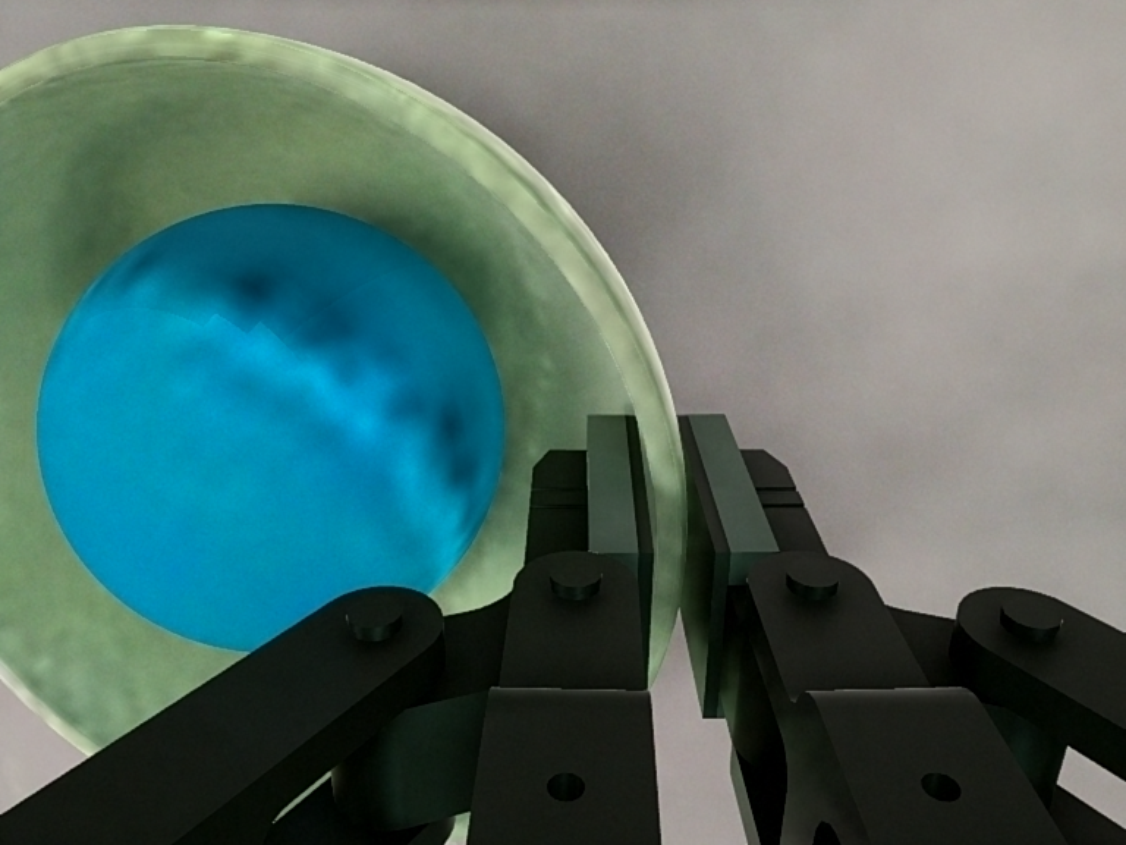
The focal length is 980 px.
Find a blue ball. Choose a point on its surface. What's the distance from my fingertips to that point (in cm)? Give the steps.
Where the fingertips would meet: at (655, 500), depth ≈ 13.2 cm
Blue ball: at (324, 426), depth ≈ 11.5 cm
Ahead = object depth − fingertip depth = 11.5 − 13.2 = -1.7 cm
Right of the fingertips ≈ -4.0 cm
Down from the fingertips ≈ -1.0 cm
Total distance = √(ahead² + right² + down²) = √((-1.7)² + (-4.0)² + (-1.0)²) = 4.5 cm
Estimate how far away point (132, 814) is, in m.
0.068
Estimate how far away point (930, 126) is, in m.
0.141
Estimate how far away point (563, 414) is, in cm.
15.6
